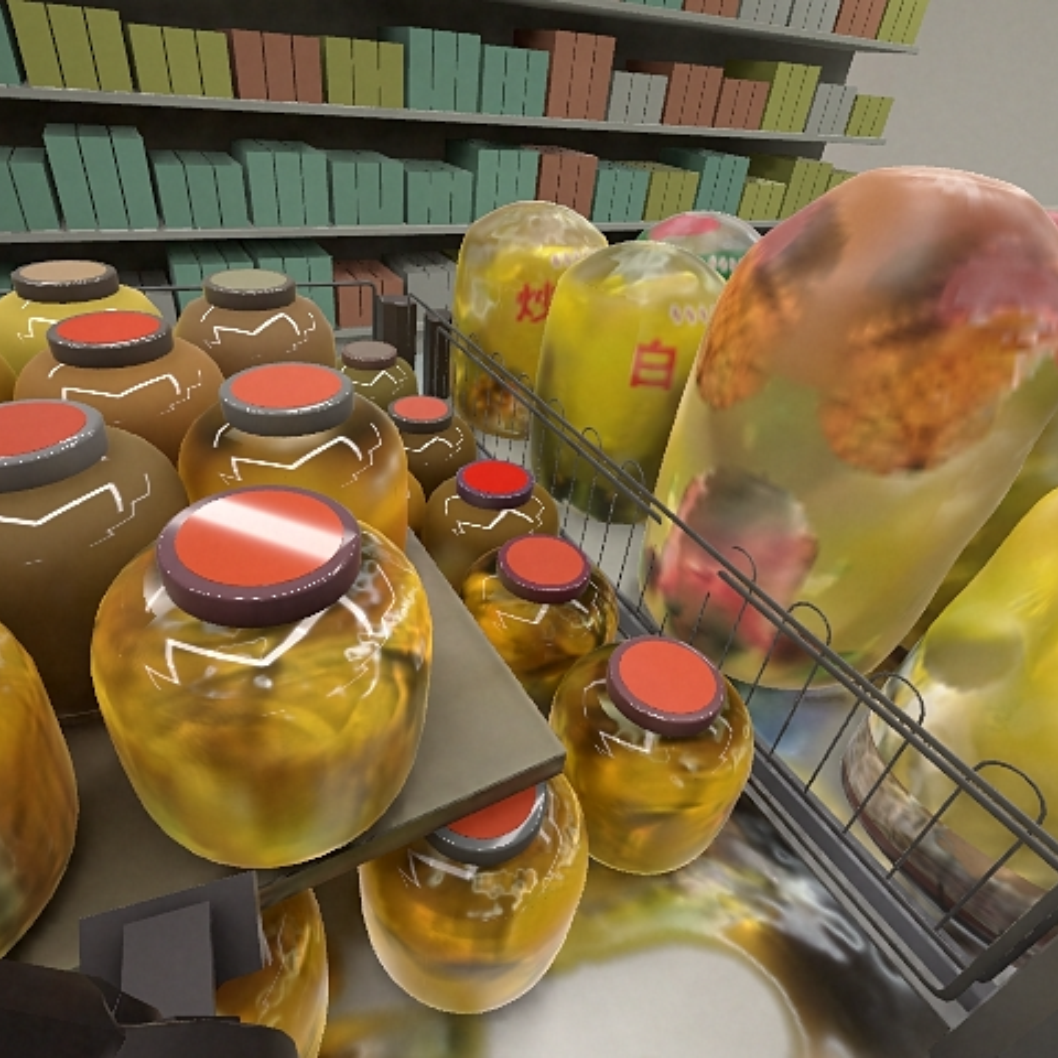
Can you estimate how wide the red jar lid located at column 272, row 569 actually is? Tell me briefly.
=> About 7.2 centimetres, judging by the image.
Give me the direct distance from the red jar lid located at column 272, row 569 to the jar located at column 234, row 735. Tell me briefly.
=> roughly 5.6 centimetres
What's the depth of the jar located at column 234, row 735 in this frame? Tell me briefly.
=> Maybe 22.0 centimetres.
